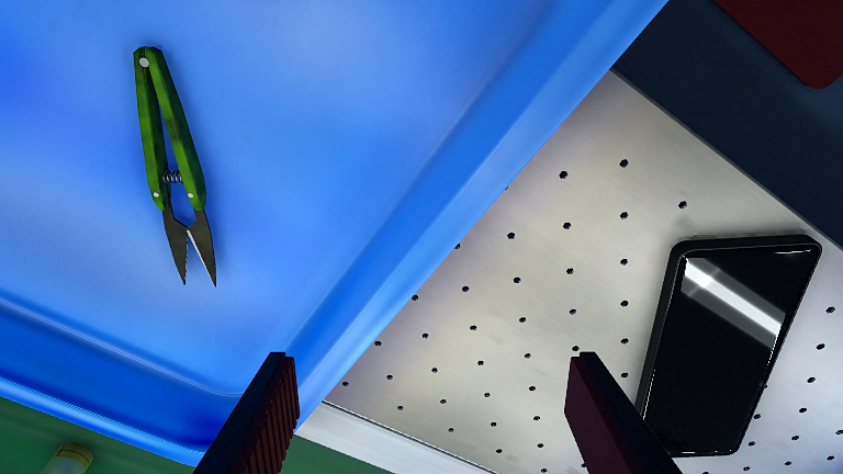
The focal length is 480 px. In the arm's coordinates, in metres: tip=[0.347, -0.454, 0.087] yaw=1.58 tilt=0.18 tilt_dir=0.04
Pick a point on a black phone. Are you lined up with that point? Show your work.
Black phone: at (754, 286)
Going straight down, the gripper lands at: (428, 265)
Offset right in the image ≈ 0.169 m
Offset up in the image ≈ -0.031 m
Image right, in the arm's axes = (cos(yaw), sin(yaw)) = (cos(1.58), sin(1.58)) = (-0.009, 1.000)
Image up, in the arm's axes = (-sin(yaw), cos(yaw)) = (-1.000, -0.009)
Move = offset right * image right + offset up * image up = 0.169 * (-0.009, 1.000) + (-0.031) * (-1.000, -0.009) = (0.029, 0.169) m
Target = tip + move = (0.347, -0.454) + (0.029, 0.169) = (0.376, -0.285) m
Distance to move = sqrt(0.029^2 + 0.169^2) = 0.171 m
Lined up (within 0.02 m)? 0.171 >= 0.02, so no
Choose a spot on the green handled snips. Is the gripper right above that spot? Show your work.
Green handled snips: at (161, 94)
Going straight down, the gripper lands at: (428, 265)
Offset right in the image ≈ -0.109 m
Offset up in the image ≈ 0.067 m
Image right, in the arm's axes = (cos(yaw), sin(yaw)) = (cos(1.58), sin(1.58)) = (-0.009, 1.000)
Image up, in the arm's axes = (-sin(yaw), cos(yaw)) = (-1.000, -0.009)
Move = offset right * image right + offset up * image up = -0.109 * (-0.009, 1.000) + 0.067 * (-1.000, -0.009) = (-0.066, -0.110) m
Target = tip + move = (0.347, -0.454) + (-0.066, -0.110) = (0.281, -0.564) m
Distance to move = sqrt((-0.066)^2 + (-0.110)^2) = 0.128 m
Lined up (within 0.02 m)? 0.128 >= 0.02, so no
